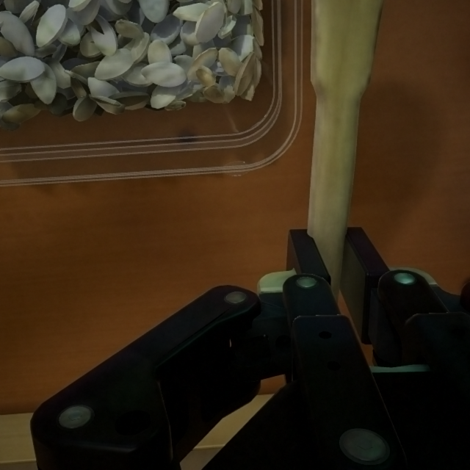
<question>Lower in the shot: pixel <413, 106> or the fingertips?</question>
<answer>The fingertips.</answer>
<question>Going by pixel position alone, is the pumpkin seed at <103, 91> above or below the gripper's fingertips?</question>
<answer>Above.</answer>
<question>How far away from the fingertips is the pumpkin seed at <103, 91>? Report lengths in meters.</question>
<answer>0.118 m.</answer>
